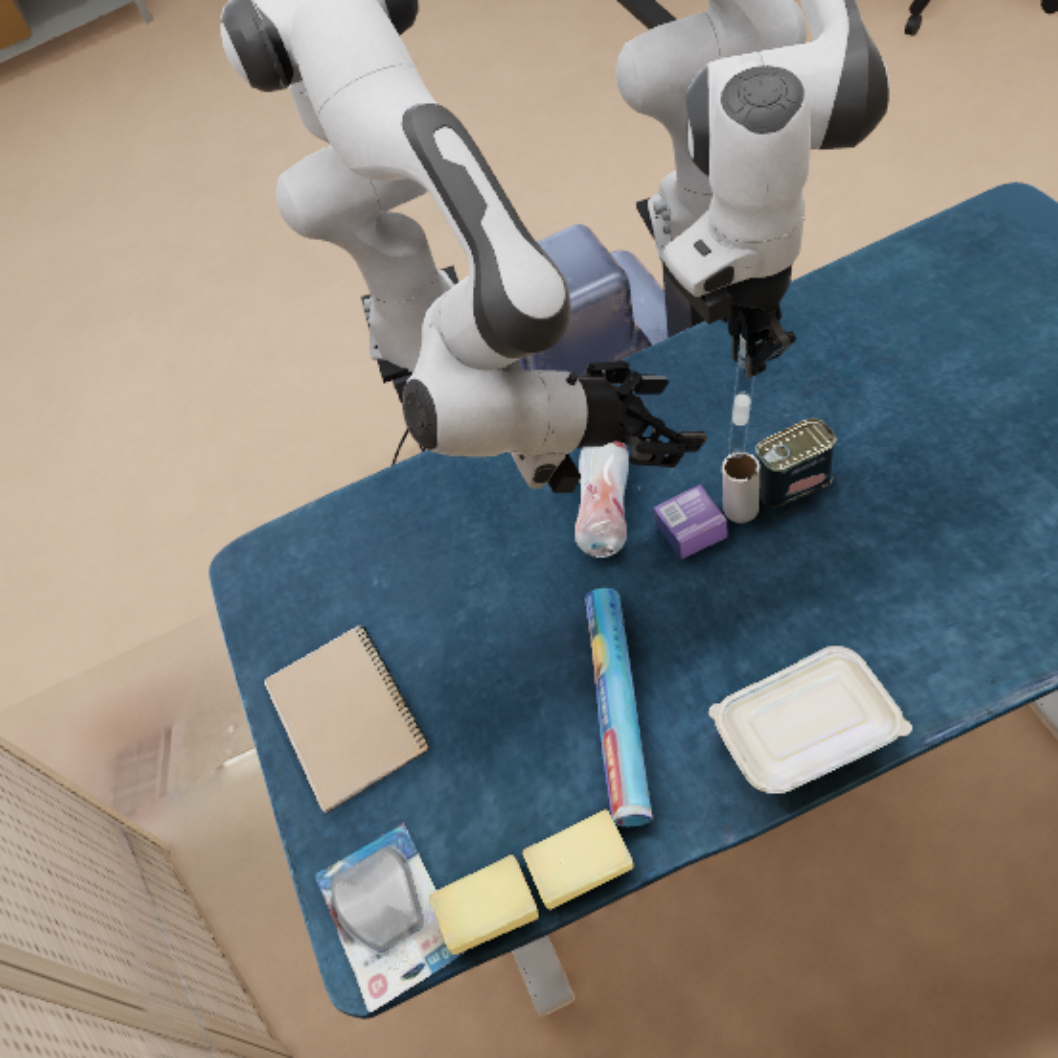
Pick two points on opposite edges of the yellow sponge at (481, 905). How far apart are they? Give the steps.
Physical size: about 10.6 cm
Opposite edges: (439, 924), (527, 885)
Size in pixels = sqrt((527 - 439)^2 + (924 - 885)^2) = 96 px
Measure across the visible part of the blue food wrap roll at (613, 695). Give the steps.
Physical size: about 29.4 cm
Opposite edges: (598, 588), (633, 825)
Size in pixels = sqrt((633 - 598)^2 + (825 - 588)^2) = 240 px
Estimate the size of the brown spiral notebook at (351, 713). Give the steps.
Physical size: about 15.6 cm
Opposite edges: (293, 746), (399, 688)
Size in pixels = sqrt((399 - 293)^2 + (746 - 688)^2) = 121 px
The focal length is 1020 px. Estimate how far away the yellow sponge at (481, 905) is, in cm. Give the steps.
Distance from the camera = focal length * physical size / size in pixels = 1020 * 10.6 / 96 = 112.6 cm
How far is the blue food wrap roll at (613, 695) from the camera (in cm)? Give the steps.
Distance from the camera = focal length * physical size / size in pixels = 1020 * 29.4 / 240 = 125.0 cm
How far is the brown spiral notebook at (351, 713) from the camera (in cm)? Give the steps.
Distance from the camera = focal length * physical size / size in pixels = 1020 * 15.6 / 121 = 131.5 cm
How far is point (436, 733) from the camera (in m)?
1.303
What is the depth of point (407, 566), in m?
1.456
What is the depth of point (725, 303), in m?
0.992
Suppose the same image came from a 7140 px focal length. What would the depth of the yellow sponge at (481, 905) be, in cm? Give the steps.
Distance from the camera = focal length * physical size / size in pixels = 7140 * 10.6 / 96 = 788.4 cm
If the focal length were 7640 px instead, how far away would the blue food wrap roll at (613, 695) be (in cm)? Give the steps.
Distance from the camera = focal length * physical size / size in pixels = 7640 * 29.4 / 240 = 935.9 cm
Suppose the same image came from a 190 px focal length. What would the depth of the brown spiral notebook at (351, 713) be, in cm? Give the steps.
Distance from the camera = focal length * physical size / size in pixels = 190 * 15.6 / 121 = 24.5 cm
